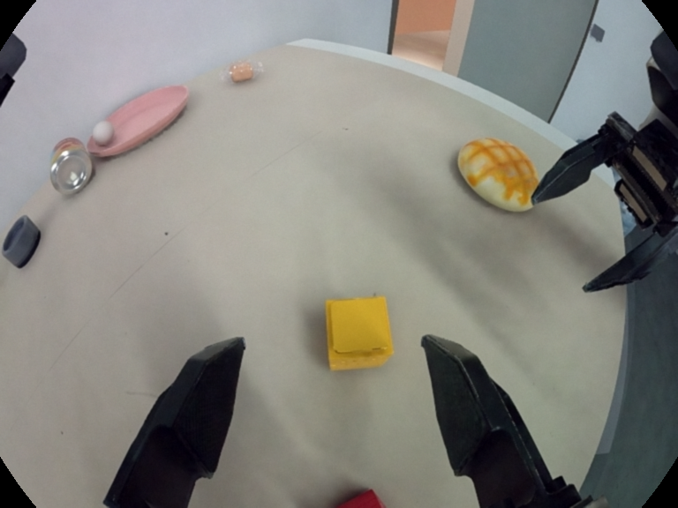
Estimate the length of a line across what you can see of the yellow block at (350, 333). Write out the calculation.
True size ≈ 3.1 cm
Edge pixels: (327, 335), (390, 331)
Apparent size = √((390 - 327)² + (335 - 331)²) = 63 px
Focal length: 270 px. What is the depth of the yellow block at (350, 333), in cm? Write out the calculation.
Distance from the camera = focal length · true size / apparent size = 270 · 3.1 / 63 = 13.3 cm
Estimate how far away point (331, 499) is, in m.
0.112
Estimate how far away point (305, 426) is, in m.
0.137
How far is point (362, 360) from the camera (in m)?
0.132
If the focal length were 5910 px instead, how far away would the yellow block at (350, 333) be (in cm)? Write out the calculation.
Distance from the camera = focal length · true size / apparent size = 5910 · 3.1 / 63 = 290.8 cm
